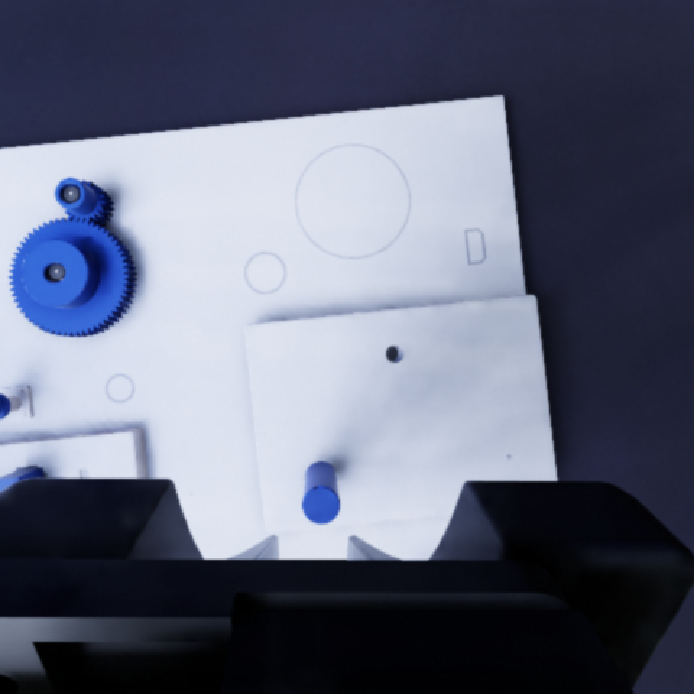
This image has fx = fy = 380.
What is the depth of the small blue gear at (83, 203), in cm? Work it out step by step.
Real size: about 2.1 cm
Edges: (80, 221), (87, 182)
Apparent size = sqrt((87 - 80)^2 + (221 - 182)^2) = 40 px
Distance = focal length * real size / apparent size = 380 * 2.1 / 40 = 19.9 cm
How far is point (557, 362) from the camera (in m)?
0.212
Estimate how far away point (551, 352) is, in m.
0.212
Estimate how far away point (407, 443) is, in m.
0.191
